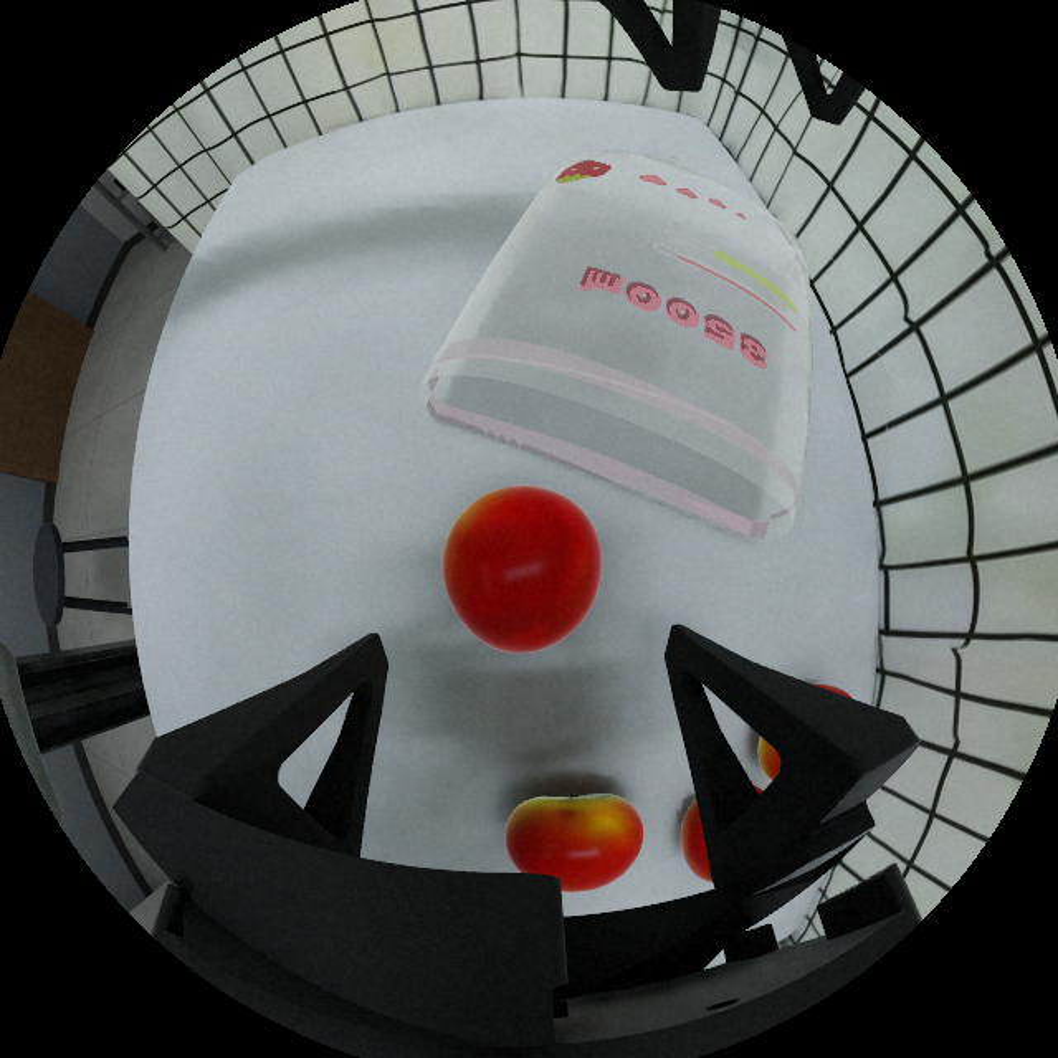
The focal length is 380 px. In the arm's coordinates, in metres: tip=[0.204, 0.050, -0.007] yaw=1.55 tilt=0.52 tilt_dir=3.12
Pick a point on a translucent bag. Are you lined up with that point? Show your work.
Translucent bag: pixel (691, 308)
Spot straight below the gripper: (525, 629)
Error right in the picture ≈ 0.071 m
Error up in the picture ≈ 0.127 m
Picture right, in the arm's axes = (cos(yaw), sin(yaw)) = (cos(1.55), sin(1.55)) = (0.021, 1.000)
Picture up, in the arm's axes = (-sin(yaw), cos(yaw)) = (-1.000, 0.021)
Move = error right * picture right + error up * picture up = 0.071 * (0.021, 1.000) + 0.127 * (-1.000, 0.021) = (-0.126, 0.074) m
Target = tip + move = (0.204, 0.050) + (-0.126, 0.074) = (0.078, 0.124) m
Distance to move = sqrt((-0.126)^2 + 0.074^2) = 0.146 m
Lined up (within 0.02 m)? 0.146 >= 0.02, so no
